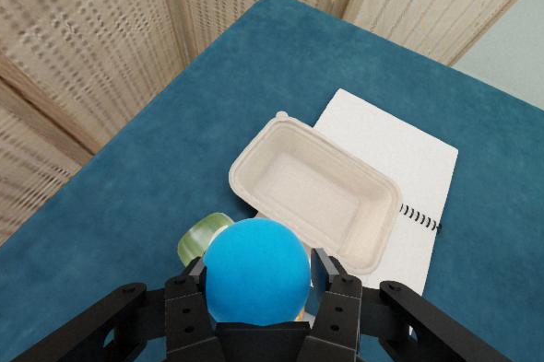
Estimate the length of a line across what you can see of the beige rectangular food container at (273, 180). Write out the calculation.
Real span ≈ 18.9 cm
Edges: (248, 144), (389, 238)
Span in pixels = √((389 - 248)² + (238 - 144)²) = 169 px
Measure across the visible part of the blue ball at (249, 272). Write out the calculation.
Real span ≈ 5.3 cm
Edges: (206, 276), (310, 267)
Span in pixels = √((310 - 206)² + (276 - 267)²) = 104 px
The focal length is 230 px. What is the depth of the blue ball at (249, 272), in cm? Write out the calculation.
Depth = focal length × real span / span in pixels = 230 × 5.3 / 104 = 11.7 cm
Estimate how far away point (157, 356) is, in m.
0.23
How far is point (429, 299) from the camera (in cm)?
28.0
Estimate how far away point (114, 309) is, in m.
0.08
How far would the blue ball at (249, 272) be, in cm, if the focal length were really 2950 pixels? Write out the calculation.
Depth = focal length × real span / span in pixels = 2950 × 5.3 / 104 = 150.3 cm
